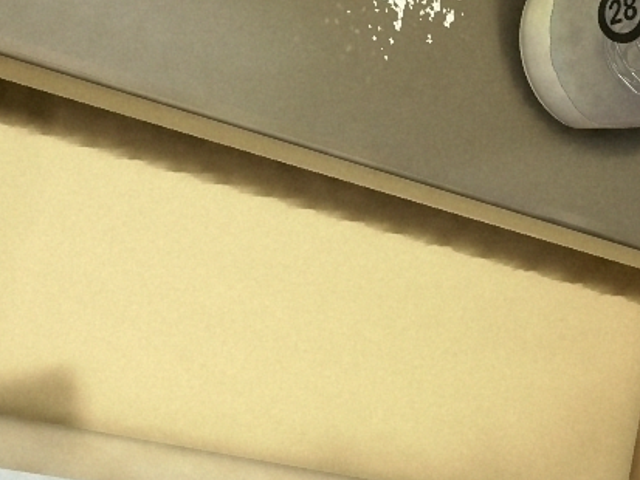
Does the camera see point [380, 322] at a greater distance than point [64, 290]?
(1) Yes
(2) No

(1)

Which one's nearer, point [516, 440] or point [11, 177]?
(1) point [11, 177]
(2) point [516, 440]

(1)

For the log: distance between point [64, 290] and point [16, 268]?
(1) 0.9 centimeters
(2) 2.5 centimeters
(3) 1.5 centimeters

(2)

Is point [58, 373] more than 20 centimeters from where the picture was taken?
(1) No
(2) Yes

(2)

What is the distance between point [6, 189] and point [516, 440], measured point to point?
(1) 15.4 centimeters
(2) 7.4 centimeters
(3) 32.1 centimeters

(3)

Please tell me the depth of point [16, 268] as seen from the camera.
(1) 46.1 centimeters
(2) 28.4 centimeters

(1)

